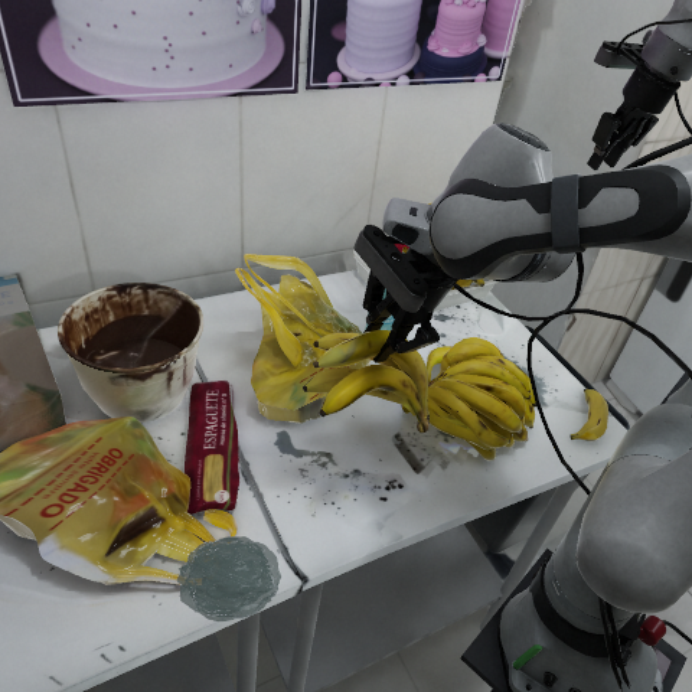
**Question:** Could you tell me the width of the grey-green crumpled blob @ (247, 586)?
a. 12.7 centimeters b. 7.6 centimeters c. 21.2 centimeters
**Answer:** a.

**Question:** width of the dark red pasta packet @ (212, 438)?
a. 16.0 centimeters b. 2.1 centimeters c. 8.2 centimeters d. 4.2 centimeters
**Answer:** c.

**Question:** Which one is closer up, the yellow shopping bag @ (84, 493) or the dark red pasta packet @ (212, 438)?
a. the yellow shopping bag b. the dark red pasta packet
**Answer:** a.

